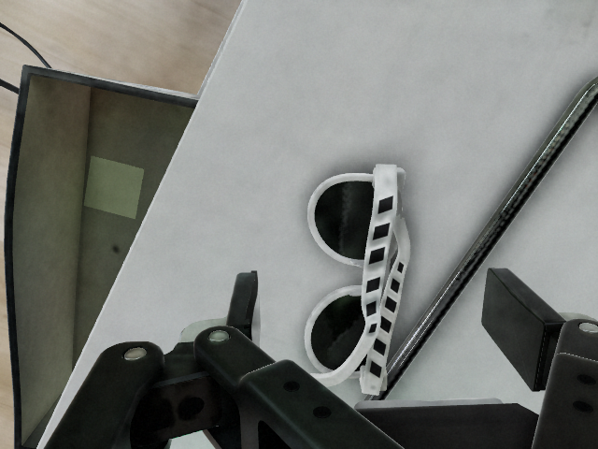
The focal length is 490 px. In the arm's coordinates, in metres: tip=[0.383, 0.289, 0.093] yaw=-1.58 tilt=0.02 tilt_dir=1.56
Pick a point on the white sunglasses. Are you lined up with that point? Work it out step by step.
White sunglasses: at (348, 215)
Spot straight below the gripper: (344, 215)
Gap right in the image ≈ 0.002 m
Gap up in the image ≈ 0.000 m
Image right, in the arm's axes = (cos(yaw), sin(yaw)) = (cos(-1.58), sin(-1.58)) = (-0.009, -1.000)
Image up, in the arm's axes = (-sin(yaw), cos(yaw)) = (1.000, -0.009)
Move = gap right × image right + gap up × image up = 0.002 × (-0.009, -1.000) + 0.000 × (1.000, -0.009) = (0.000, -0.002) m
Goal = tip + move = (0.383, 0.289) + (0.000, -0.002) = (0.383, 0.287) m
Length of the move = √(0.000² + (-0.002)²) = 0.002 m
Lined up (within 0.02 m)? 0.002 < 0.02, so yes
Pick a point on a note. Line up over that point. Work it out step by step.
Note: at (105, 177)
Spot straight below the gripper: (344, 215)
Gap right in the image ≈ -0.196 m
Gap up in the image ≈ -0.030 m (measured in the arm's xy plane; from this camera angle, the point appears above the landing spot)
Image right, in the arm's axes = (cos(yaw), sin(yaw)) = (cos(-1.58), sin(-1.58)) = (-0.009, -1.000)
Image up, in the arm's axes = (-sin(yaw), cos(yaw)) = (1.000, -0.009)
Move = gap right × image right + gap up × image up = -0.196 × (-0.009, -1.000) + (-0.030) × (1.000, -0.009) = (-0.028, 0.196) m
Goal = tip + move = (0.383, 0.289) + (-0.028, 0.196) = (0.355, 0.485) m
Length of the move = √((-0.028)² + 0.196²) = 0.198 m
Already lined up (within 0.02 m)? 0.198 ≥ 0.02, so no
